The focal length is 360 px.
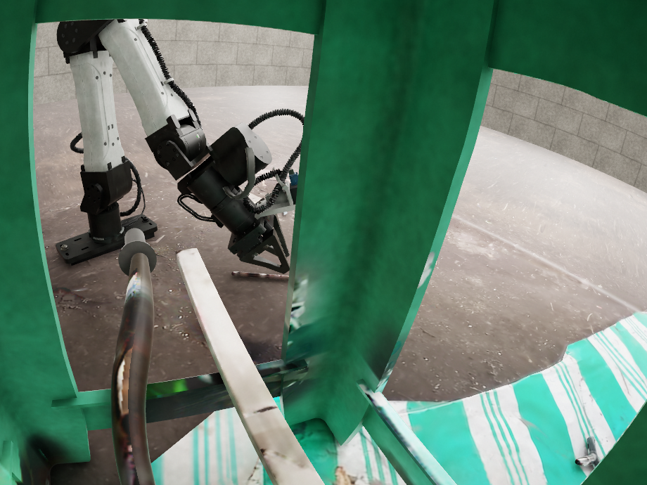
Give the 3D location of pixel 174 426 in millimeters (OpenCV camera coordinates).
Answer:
(-158, 204, 339)

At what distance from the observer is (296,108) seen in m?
2.168

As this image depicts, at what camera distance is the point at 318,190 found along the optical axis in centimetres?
20.7

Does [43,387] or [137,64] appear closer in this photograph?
[43,387]

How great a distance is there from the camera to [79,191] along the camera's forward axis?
78.9 centimetres

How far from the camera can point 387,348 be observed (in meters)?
0.249

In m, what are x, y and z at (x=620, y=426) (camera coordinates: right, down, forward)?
(0.474, 0.295, 0.389)

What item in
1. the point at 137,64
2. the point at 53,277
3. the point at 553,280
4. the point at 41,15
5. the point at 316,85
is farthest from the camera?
the point at 553,280

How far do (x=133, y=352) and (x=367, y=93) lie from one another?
0.759ft

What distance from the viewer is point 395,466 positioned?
26.8 cm

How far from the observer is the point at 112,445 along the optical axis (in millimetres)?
293

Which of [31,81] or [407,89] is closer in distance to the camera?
[31,81]

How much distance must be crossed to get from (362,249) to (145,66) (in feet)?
1.317

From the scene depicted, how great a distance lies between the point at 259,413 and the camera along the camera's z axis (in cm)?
22.7

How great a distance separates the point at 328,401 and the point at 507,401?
0.858 feet

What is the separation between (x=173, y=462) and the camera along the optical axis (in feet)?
0.989

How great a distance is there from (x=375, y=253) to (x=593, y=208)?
1625mm
